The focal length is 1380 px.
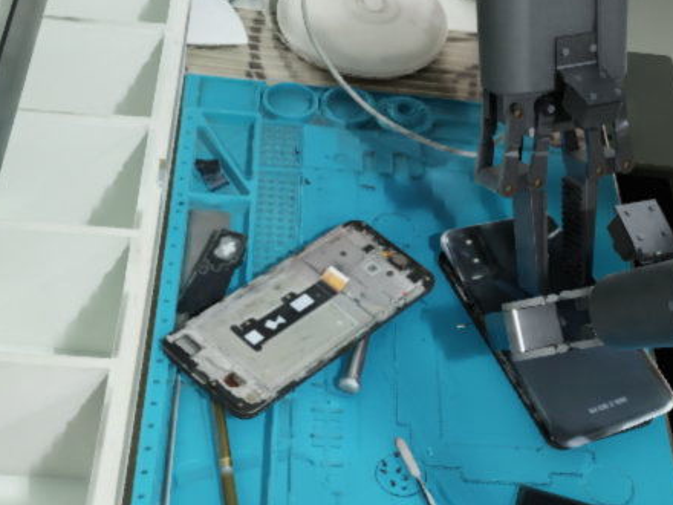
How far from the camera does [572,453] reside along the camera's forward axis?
0.780m

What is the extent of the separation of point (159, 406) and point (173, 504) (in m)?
0.057

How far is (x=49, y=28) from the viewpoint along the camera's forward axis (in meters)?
0.849

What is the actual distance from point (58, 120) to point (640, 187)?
2.507 ft

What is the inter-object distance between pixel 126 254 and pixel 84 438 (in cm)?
9.7

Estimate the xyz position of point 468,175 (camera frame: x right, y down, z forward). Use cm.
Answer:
(9.0, -5.3, 93.9)

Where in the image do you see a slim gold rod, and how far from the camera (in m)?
[230, 490], 0.731 m

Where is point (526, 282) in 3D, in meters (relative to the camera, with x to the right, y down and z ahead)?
(0.112, 0.018, 0.807)

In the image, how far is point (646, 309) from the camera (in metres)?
0.664

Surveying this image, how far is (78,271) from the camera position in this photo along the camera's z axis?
2.448 feet

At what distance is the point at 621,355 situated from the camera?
31.74 inches

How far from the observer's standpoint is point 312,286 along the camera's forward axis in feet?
2.718

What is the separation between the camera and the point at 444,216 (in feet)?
2.975

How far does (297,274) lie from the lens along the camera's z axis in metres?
0.835

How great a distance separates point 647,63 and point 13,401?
1.035 meters
